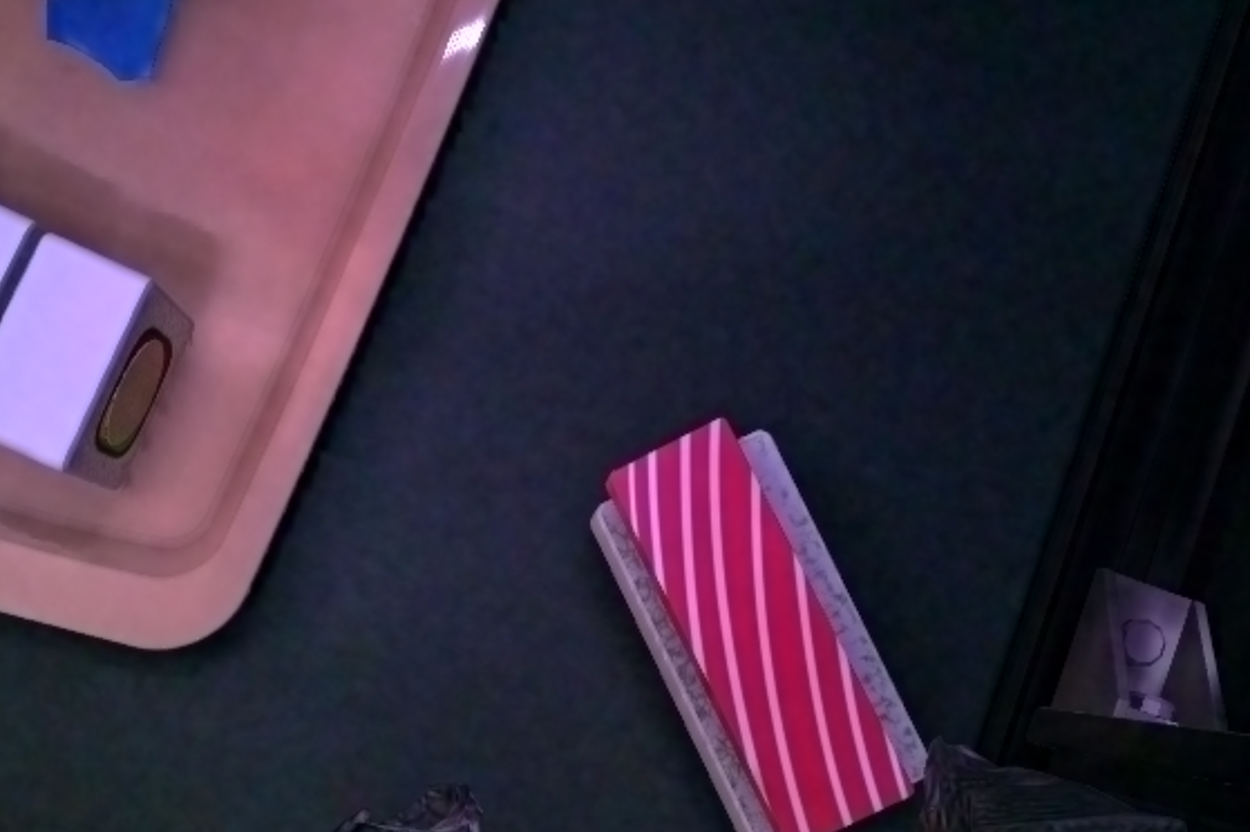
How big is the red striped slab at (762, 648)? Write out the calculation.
Actual span ≈ 7.5 cm
Endpoints: (662, 447), (851, 825)
Span in the image = √((851 − 662)² + (825 − 447)²) = 423 px
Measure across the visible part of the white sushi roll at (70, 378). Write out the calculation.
Actual span ≈ 3.7 cm
Endpoints: (33, 460), (123, 266)
Span in the image = √((123 − 33)² + (460 − 266)²) = 214 px
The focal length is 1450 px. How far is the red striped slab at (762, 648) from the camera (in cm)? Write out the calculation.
Distance = focal length × actual span / span in the image = 1450 × 7.5 / 423 = 25.7 cm
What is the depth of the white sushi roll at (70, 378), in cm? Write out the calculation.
Distance = focal length × actual span / span in the image = 1450 × 3.7 / 214 = 25.1 cm
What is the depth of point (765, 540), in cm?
25.8
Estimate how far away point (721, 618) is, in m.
0.257
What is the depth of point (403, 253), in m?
0.291
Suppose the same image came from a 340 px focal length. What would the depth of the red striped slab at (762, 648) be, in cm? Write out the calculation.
Distance = focal length × actual span / span in the image = 340 × 7.5 / 423 = 6.0 cm
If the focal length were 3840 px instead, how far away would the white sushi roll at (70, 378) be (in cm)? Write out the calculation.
Distance = focal length × actual span / span in the image = 3840 × 3.7 / 214 = 66.4 cm
